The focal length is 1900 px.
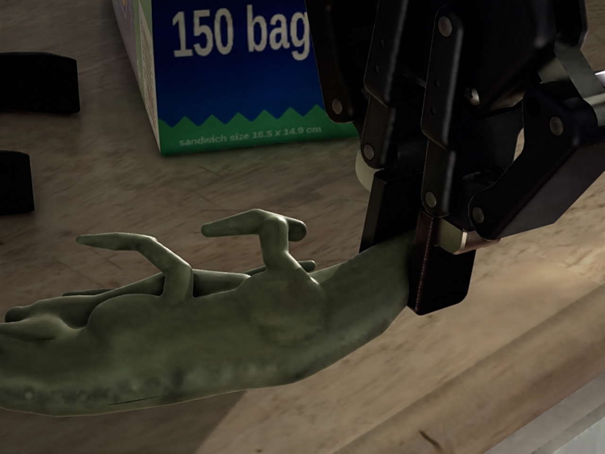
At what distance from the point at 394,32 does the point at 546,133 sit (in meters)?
0.06

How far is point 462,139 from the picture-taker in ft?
1.82

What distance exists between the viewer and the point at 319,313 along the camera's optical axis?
56.8cm

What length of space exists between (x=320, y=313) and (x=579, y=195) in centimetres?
8.5

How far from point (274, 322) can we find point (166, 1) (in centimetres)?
20.6

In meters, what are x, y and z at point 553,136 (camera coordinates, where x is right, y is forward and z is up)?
(0.068, 0.515, 0.024)

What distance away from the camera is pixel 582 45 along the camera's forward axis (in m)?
0.53

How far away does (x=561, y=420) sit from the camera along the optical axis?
68.3 centimetres

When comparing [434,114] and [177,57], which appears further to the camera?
[177,57]

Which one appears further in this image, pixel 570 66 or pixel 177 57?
pixel 177 57

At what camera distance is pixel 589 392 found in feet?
2.29

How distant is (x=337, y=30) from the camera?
1.936 ft

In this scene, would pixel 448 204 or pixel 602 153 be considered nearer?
pixel 602 153

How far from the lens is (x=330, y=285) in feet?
1.90

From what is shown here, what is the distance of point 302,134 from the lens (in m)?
0.77

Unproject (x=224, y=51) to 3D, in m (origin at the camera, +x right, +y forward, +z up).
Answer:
(-0.030, 0.744, 0.069)

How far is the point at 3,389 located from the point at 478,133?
0.16 m
